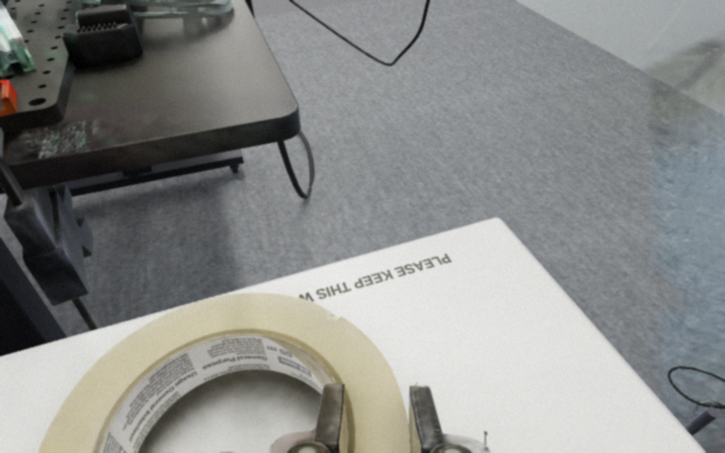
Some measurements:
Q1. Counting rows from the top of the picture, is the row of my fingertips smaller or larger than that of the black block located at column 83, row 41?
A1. Larger

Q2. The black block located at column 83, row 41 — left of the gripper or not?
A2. Yes

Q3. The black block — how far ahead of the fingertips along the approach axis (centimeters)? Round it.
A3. 26 cm

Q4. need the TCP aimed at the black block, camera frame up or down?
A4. Up

